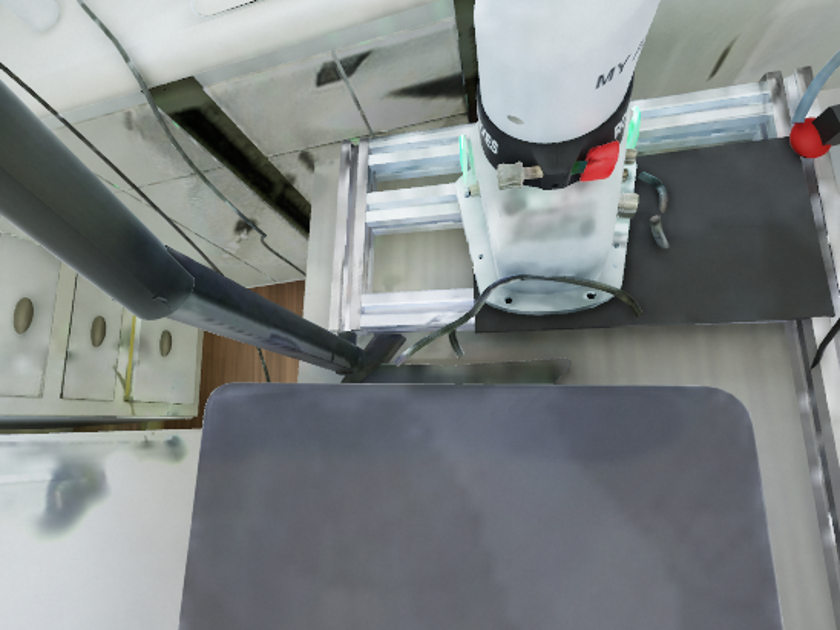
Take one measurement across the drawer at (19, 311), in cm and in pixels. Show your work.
True size ≈ 34.0 cm
Edges: (5, 395), (32, 243)
Size in the image = √((32 − 5)² + (395 − 243)²) = 154 px
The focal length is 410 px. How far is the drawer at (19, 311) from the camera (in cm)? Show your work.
Depth = focal length × true size / size in the image = 410 × 34.0 / 154 = 90.5 cm
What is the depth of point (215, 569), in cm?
32.1
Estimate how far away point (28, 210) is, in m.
0.15
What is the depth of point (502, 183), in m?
0.33
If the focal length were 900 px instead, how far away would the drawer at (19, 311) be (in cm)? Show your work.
Depth = focal length × true size / size in the image = 900 × 34.0 / 154 = 198.7 cm
